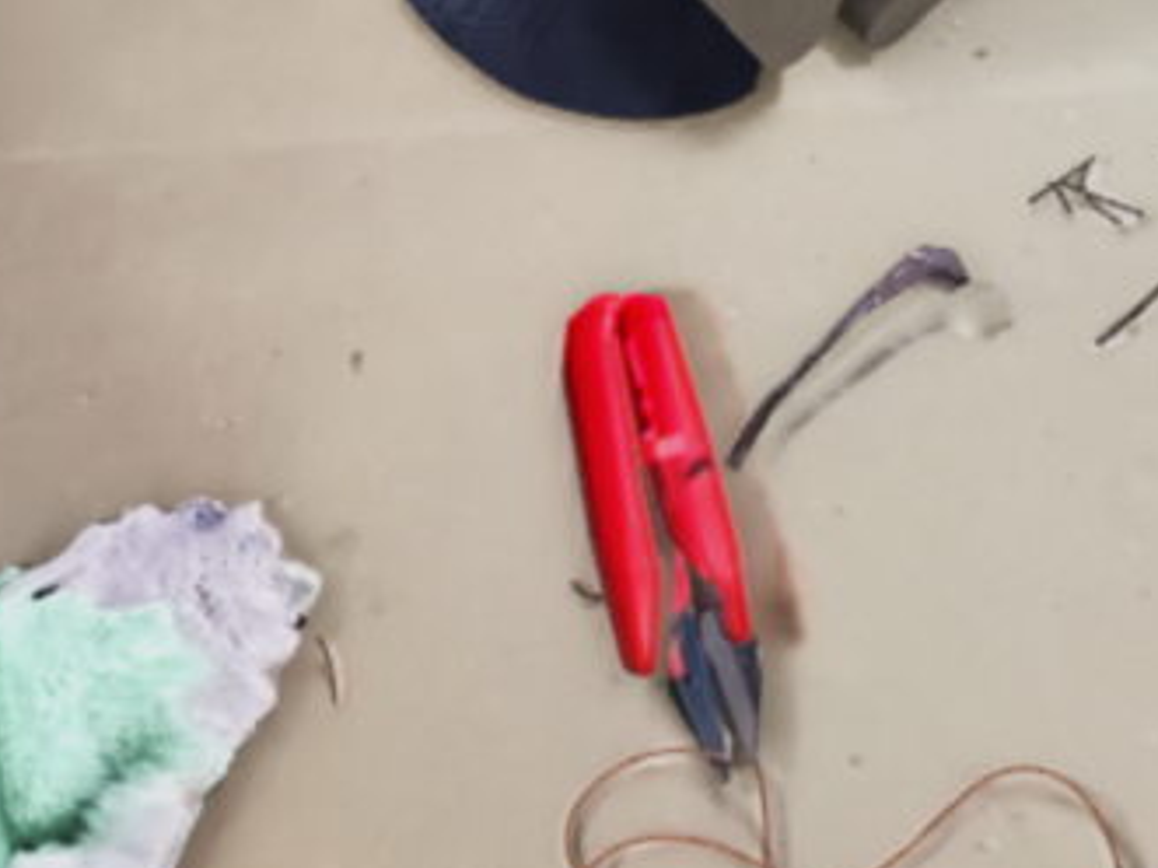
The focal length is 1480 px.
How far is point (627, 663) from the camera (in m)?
0.316
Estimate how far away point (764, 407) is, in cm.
33.3
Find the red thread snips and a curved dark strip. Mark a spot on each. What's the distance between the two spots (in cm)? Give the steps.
Red thread snips: pixel (645, 390), depth ≈ 33.5 cm
Curved dark strip: pixel (928, 257), depth ≈ 33.2 cm
Offset in the image plane ≈ 7.0 cm
Depth offset = 33.5 - 33.2 = 0.3 cm
Distance = √(offset in the image plane² + depth offset²) = √(7.0² + 0.3²) = 7.0 cm
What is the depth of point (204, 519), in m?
0.362
